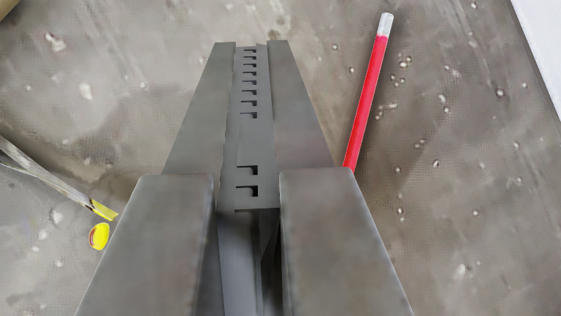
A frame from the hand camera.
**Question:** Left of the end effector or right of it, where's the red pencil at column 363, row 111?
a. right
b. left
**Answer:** a. right

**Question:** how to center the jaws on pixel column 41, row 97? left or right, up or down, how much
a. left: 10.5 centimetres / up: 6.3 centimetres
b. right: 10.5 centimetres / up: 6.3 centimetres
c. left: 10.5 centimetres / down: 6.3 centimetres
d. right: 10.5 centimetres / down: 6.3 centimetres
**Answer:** c. left: 10.5 centimetres / down: 6.3 centimetres

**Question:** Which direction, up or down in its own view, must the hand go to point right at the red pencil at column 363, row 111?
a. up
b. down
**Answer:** b. down

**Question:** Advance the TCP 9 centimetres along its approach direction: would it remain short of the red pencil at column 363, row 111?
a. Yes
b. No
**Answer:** a. Yes

